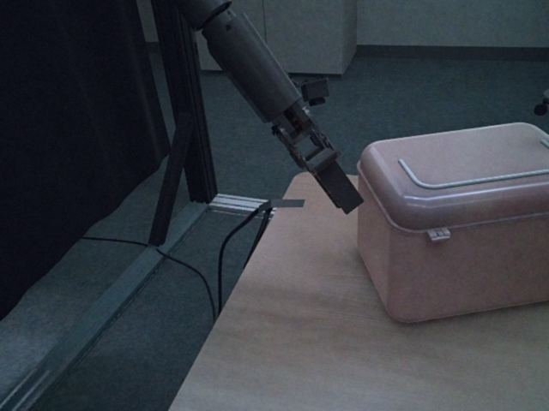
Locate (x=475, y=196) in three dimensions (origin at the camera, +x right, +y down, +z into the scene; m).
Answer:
(0.185, -0.008, 0.459)

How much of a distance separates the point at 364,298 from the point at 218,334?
0.556ft

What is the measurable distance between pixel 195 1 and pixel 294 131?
0.152 meters

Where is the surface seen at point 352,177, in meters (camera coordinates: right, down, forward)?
(0.125, -0.045, 0.795)

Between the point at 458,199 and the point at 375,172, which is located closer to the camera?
the point at 458,199

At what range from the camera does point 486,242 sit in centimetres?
48.0

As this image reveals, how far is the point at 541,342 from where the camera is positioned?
0.501 metres

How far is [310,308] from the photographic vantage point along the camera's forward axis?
563 millimetres

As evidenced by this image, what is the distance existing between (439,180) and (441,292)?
11.6 centimetres

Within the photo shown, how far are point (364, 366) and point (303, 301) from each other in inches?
4.31

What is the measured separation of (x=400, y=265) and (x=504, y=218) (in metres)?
0.106

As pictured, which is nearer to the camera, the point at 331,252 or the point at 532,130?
the point at 532,130

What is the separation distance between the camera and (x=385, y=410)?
45.1 centimetres

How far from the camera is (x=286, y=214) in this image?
72.3 cm

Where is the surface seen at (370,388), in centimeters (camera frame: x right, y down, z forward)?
(9.0, 17.3, 47.1)

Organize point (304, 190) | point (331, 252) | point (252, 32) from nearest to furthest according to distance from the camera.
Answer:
point (252, 32), point (331, 252), point (304, 190)

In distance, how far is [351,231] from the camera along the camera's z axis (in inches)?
26.66

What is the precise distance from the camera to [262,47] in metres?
0.452

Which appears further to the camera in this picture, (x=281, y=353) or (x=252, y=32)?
(x=281, y=353)

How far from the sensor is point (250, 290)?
23.42 inches

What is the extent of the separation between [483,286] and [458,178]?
0.391 ft

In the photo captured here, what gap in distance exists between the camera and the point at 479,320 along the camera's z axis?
0.530 metres

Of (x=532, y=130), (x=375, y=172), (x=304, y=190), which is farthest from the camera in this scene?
(x=304, y=190)
